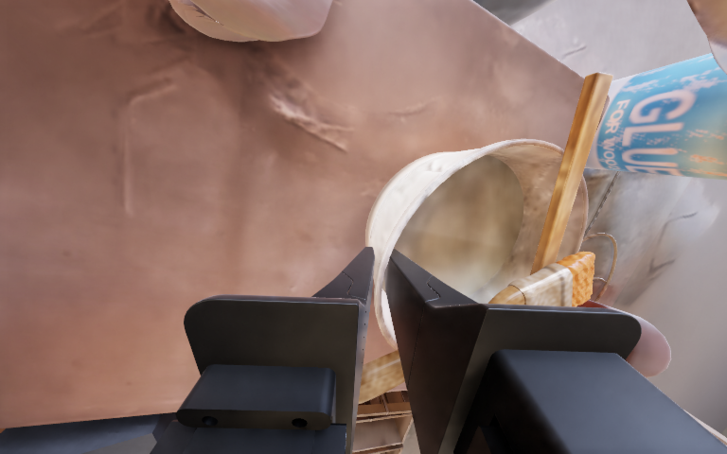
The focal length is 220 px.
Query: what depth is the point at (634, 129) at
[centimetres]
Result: Approx. 57.8 centimetres.
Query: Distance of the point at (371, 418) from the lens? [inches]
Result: Approx. 22.0 inches.
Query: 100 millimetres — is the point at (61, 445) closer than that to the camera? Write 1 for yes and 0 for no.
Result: 0
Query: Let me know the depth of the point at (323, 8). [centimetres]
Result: Approx. 12.3 centimetres.
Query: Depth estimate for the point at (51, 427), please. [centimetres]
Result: Approx. 20.8 centimetres.
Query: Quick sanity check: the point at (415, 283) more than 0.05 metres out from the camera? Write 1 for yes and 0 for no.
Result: 1
